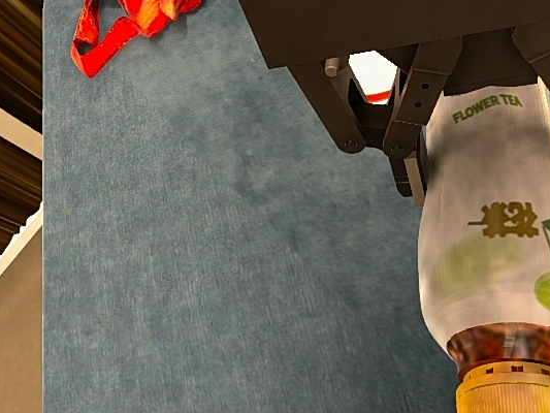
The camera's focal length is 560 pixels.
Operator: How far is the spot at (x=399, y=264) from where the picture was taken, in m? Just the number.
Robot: 0.374
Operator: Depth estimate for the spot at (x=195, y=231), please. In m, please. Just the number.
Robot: 0.441
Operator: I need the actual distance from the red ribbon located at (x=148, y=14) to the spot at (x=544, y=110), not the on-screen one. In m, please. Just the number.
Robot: 0.388
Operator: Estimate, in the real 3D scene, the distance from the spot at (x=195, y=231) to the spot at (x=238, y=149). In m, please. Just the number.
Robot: 0.075
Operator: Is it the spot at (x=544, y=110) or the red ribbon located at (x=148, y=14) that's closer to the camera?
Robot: spot at (x=544, y=110)
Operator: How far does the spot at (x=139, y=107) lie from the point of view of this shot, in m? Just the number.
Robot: 0.510
